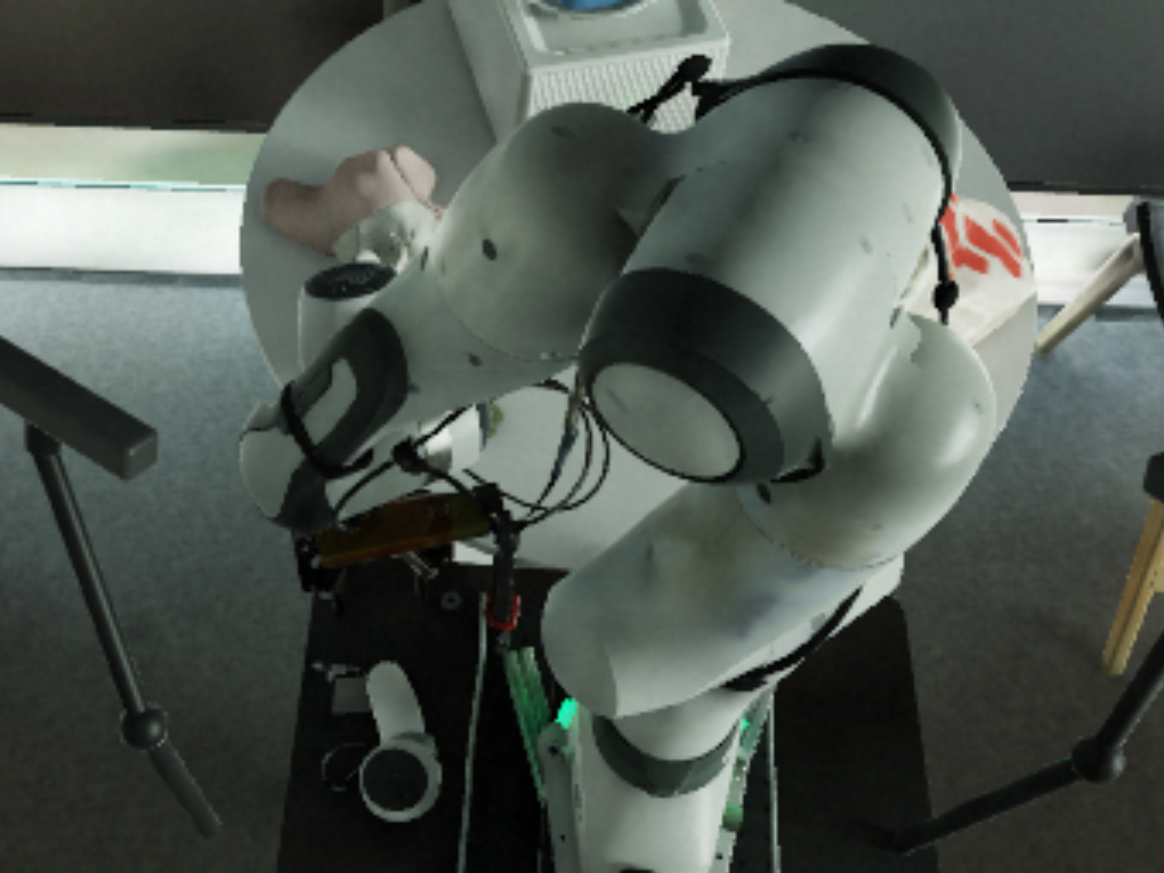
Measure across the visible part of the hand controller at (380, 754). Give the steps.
Real size ≈ 14.3 cm
Edge pixels: (375, 668), (384, 817)
Size in the image = sqrt((384 - 375)^2 + (817 - 668)^2) = 149 px
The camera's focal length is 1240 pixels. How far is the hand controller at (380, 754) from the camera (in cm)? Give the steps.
Depth = focal length * real size / size in the image = 1240 * 14.3 / 149 = 119.0 cm
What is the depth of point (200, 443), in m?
2.293
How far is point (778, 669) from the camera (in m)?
0.834
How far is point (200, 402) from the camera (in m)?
2.339
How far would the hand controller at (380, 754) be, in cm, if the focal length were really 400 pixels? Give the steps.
Depth = focal length * real size / size in the image = 400 * 14.3 / 149 = 38.4 cm
